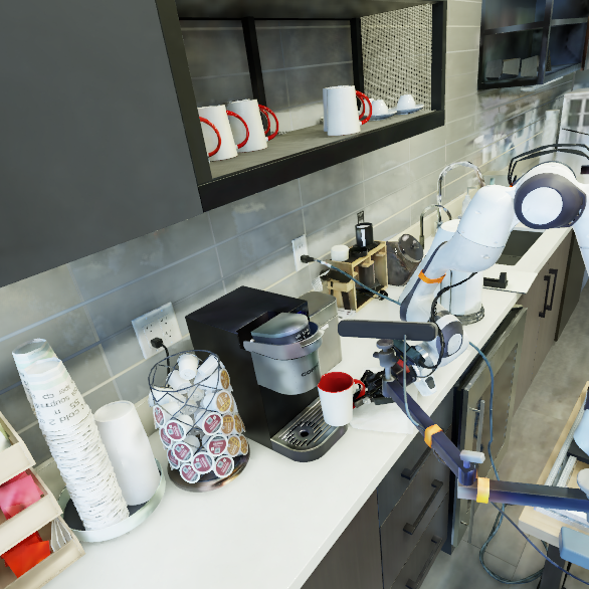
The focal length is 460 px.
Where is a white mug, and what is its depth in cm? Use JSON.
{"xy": [337, 400], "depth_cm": 109.1}
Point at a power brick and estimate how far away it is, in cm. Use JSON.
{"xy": [573, 547], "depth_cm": 89.7}
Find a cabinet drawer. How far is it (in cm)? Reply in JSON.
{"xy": [417, 559], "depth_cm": 148.3}
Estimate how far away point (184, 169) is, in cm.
79.4
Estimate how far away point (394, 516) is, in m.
1.221
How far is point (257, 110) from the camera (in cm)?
111.0
